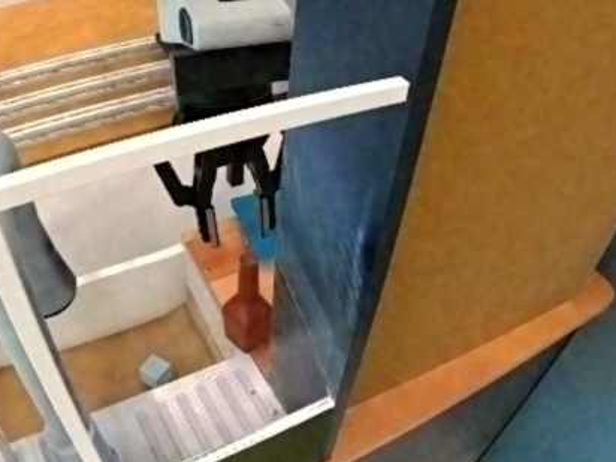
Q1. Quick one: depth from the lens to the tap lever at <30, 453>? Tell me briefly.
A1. It's about 35.5 centimeters away.

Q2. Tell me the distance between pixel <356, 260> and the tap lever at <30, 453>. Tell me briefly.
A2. It's about 26.0 centimeters.

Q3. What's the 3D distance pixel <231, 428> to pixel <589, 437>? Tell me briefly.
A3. Just about 51.8 centimeters.

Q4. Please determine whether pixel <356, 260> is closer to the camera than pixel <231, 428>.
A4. Yes

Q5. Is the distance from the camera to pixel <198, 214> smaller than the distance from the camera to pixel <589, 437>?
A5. Yes

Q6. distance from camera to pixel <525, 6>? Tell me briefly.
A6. Pixel <525, 6> sits about 26.0 centimeters away.

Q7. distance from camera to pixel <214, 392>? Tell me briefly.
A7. 47.8 centimeters.

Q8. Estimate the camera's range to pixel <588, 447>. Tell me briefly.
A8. That's 71.0 centimeters.

